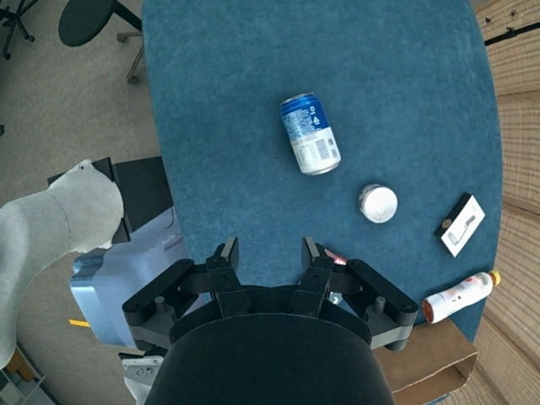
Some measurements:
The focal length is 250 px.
<question>Compute the depth of the dark pole @ column 487, row 43 in camera coordinates. Tell me briefly.</question>
<answer>Roughly 21.3 inches from the viewpoint.</answer>
<question>Between point column 309, row 310 and the white bottle @ column 434, row 313, which is nearer the lens? Tell me briefly.</question>
<answer>Closer: point column 309, row 310</answer>
<question>Tell me the distance between the black seat @ column 92, row 17 and the drink can @ column 305, row 137. Answer in a sentence.</question>
<answer>They're about 36.3 inches apart.</answer>
<question>depth of the black seat @ column 92, row 17
Answer in a sentence.</question>
<answer>The black seat @ column 92, row 17 sits about 22.3 inches away.</answer>
<question>Is it the case that the drink can @ column 305, row 137 lies farther from the camera than point column 488, row 353? (Y/N)</question>
<answer>N.</answer>
<question>Out of point column 522, row 251 and point column 311, row 313, which one is the farther away? Tell me briefly.</question>
<answer>Probably point column 522, row 251.</answer>
<question>What is the true 3D distance from point column 311, row 313 to the dark pole @ column 487, row 43? Answer in a sentence.</question>
<answer>The distance is about 43.0 inches.</answer>
<question>camera to point column 504, row 117 distance pls
Answer in a sentence.</question>
<answer>The camera is 29.7 inches from point column 504, row 117.</answer>
